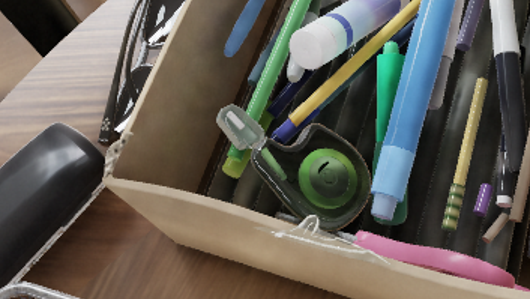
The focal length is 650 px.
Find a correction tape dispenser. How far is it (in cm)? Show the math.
Location: (332, 169)
Endpoints: (289, 145), (357, 214)
Size in the image = √((357 − 289)² + (214 − 145)²) = 97 px
Actual size ≈ 4.8 cm
Distance from the camera = focal length × actual size / size in the image = 650 × 4.8 / 97 = 32.2 cm
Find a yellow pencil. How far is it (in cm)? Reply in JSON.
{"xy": [392, 26], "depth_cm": 35.6}
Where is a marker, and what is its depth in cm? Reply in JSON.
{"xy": [500, 36], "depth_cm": 34.0}
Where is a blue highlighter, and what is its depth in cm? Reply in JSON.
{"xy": [385, 178], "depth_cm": 31.3}
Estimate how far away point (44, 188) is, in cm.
38.3
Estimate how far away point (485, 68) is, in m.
0.371
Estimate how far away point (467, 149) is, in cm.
32.5
